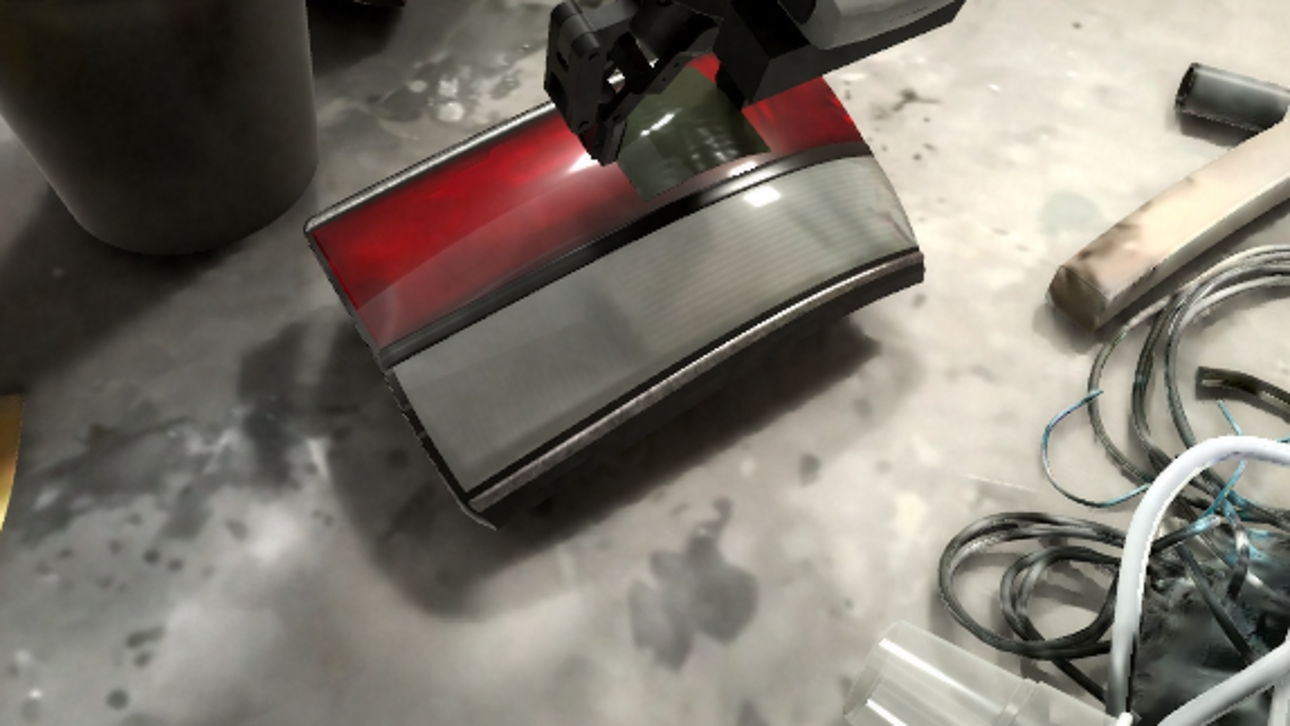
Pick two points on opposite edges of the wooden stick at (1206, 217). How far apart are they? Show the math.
Actual size: about 4.4 cm
Endpoints: (1182, 179), (1222, 240)
Apparent size = sqrt((1222 - 1182)^2 + (240 - 179)^2) = 73 px
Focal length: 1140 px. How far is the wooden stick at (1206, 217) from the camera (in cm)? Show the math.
Depth = focal length * actual size / apparent size = 1140 * 4.4 / 73 = 68.7 cm
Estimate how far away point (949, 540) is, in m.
0.559
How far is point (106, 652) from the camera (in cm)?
51.2
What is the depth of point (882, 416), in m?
0.602
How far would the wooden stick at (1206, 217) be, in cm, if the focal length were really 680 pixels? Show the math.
Depth = focal length * actual size / apparent size = 680 * 4.4 / 73 = 41.0 cm
